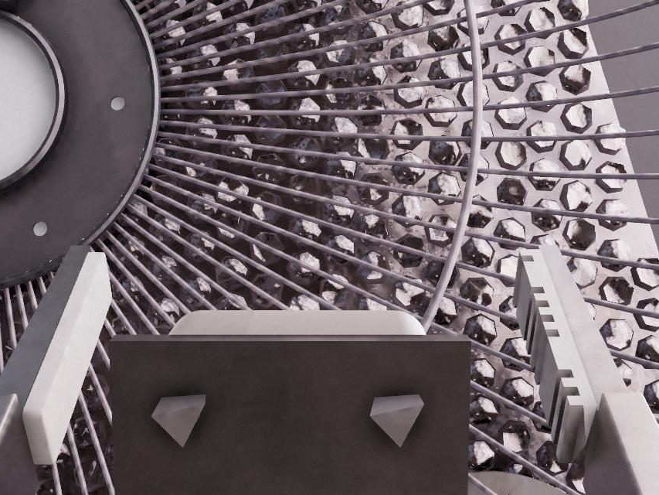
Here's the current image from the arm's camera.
- How long would a straight line from pixel (641, 259) to pixel (84, 353) be? (in centimeters) Number only.
= 18.3
- Give me the depth of pixel (202, 341). (in centimeters) Number only.
= 6.7
- closest to cam between pixel (219, 141) and pixel (263, 370)?
= pixel (263, 370)
